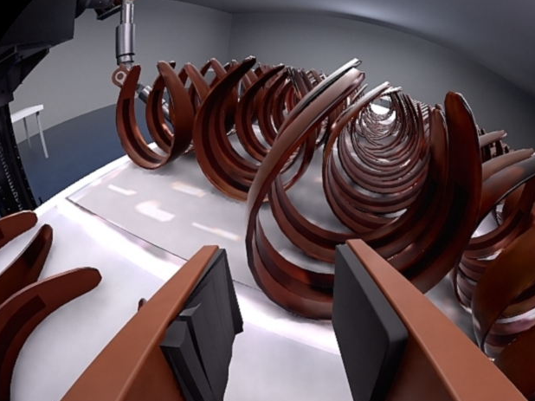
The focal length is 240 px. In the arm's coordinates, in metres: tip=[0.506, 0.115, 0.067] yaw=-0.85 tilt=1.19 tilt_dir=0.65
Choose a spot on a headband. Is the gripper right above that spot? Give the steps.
Headband: pixel (272, 280)
Going straight down, the gripper lands at: (263, 378)
Error right in the picture ~ 0.002 m
Error up in the picture ~ 0.053 m
Picture right, in the arm's axes = (cos(yaw), sin(yaw)) = (cos(-0.85), sin(-0.85)) = (0.660, -0.751)
Picture up, in the arm's axes = (-sin(yaw), cos(yaw)) = (0.751, 0.660)
Move = error right * picture right + error up * picture up = 0.002 * (0.660, -0.751) + 0.053 * (0.751, 0.660) = (0.041, 0.033) m
New position = tip + move = (0.506, 0.115) + (0.041, 0.033) = (0.547, 0.148) m
Distance to move = sqrt(0.041**2 + 0.033**2) = 0.053 m
Lined up (within 0.02 m)? 0.053 >= 0.02, so no
